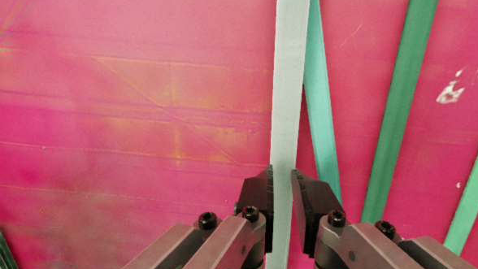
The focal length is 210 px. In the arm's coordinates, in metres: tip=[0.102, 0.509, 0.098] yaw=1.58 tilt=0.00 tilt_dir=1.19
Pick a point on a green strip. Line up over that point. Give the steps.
Green strip: pixel (421, 23)
Going straight down, the gripper lands at: (280, 167)
Gap right in the image ≈ 0.081 m
Gap up in the image ≈ 0.088 m
Image right, in the arm's axes = (cos(yaw), sin(yaw)) = (cos(1.58), sin(1.58)) = (-0.009, 1.000)
Image up, in the arm's axes = (-sin(yaw), cos(yaw)) = (-1.000, -0.009)
Move = gap right × image right + gap up × image up = 0.081 × (-0.009, 1.000) + 0.088 × (-1.000, -0.009) = (-0.089, 0.080) m
New position = tip + move = (0.102, 0.509) + (-0.089, 0.080) = (0.013, 0.589) m
Distance to move = √((-0.089)² + 0.080²) = 0.120 m
Already lined up (within 0.02 m)? 0.120 ≥ 0.02, so no
